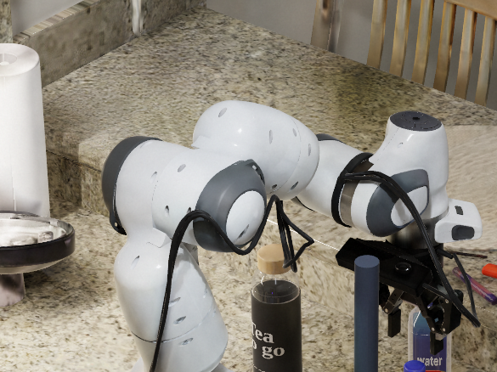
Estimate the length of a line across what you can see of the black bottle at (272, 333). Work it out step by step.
Real size ≈ 7.2 cm
Edge pixels: (251, 334), (301, 333)
Apparent size = √((301 − 251)² + (334 − 333)²) = 50 px
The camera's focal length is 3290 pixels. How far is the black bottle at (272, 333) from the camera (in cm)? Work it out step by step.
Depth = focal length × real size ÷ apparent size = 3290 × 7.2 ÷ 50 = 473.8 cm
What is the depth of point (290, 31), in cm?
586.4
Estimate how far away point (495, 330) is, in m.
4.78
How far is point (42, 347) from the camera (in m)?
4.89
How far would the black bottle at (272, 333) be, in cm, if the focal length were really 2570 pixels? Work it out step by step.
Depth = focal length × real size ÷ apparent size = 2570 × 7.2 ÷ 50 = 370.1 cm
